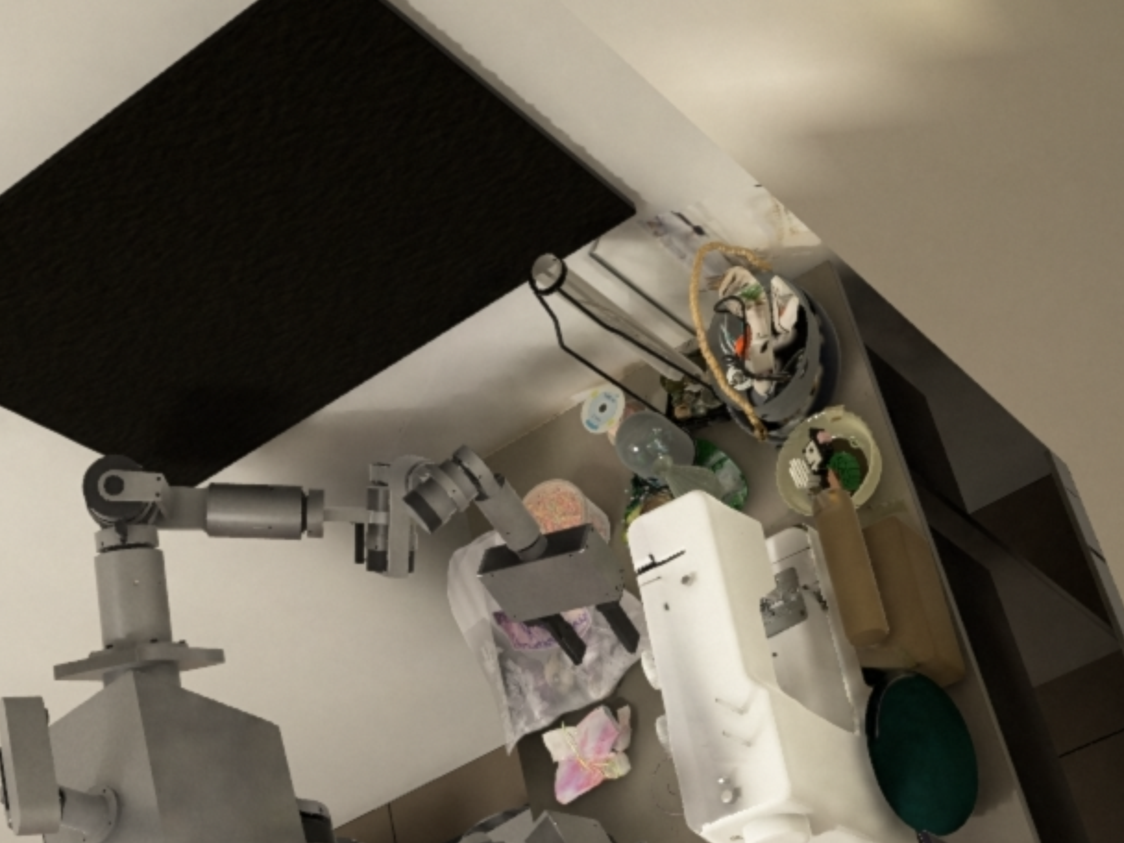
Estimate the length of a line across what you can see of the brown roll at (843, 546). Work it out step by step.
Actual span ≈ 18.2 cm
Edge pixels: (828, 488), (870, 644)
Span in the image = sqrt((870 - 828)^2 + (644 - 488)^2) = 162 px
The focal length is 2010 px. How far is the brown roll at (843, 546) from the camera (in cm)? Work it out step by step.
Distance from the camera = focal length * actual span / span in the image = 2010 * 18.2 / 162 = 225.8 cm
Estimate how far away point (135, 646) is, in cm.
229.3
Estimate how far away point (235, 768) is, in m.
2.266
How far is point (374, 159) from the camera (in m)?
2.135
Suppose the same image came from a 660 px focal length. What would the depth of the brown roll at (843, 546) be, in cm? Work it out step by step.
Distance from the camera = focal length * actual span / span in the image = 660 * 18.2 / 162 = 74.1 cm
